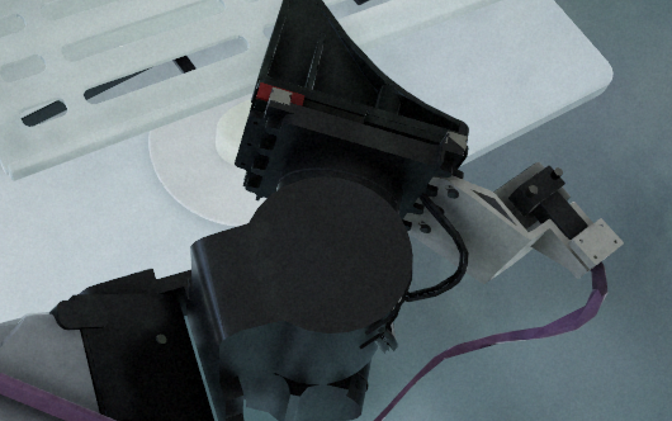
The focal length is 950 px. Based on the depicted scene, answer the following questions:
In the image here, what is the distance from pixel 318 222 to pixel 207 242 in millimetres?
38

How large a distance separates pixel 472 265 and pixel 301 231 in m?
0.169

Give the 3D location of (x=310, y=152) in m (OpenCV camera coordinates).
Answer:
(-0.012, -0.026, 0.419)

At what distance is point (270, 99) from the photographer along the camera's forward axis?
0.406 metres

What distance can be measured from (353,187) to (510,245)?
132 mm

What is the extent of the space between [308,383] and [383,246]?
6.8 cm

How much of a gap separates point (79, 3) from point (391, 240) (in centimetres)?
51.8

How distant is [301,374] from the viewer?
34.6 cm

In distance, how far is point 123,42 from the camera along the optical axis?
741 millimetres

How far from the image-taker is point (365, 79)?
0.455m

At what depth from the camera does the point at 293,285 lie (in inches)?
12.18

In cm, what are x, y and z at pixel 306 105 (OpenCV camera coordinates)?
(-1.3, -4.6, 41.8)

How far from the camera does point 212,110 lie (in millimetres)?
788

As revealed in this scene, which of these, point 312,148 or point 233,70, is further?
point 233,70

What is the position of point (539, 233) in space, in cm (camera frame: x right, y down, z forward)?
(9.0, 1.0, 42.8)

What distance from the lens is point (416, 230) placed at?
1.544 ft

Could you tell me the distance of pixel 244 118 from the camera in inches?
29.70

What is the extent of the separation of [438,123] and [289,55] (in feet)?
0.257

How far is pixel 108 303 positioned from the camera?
366mm
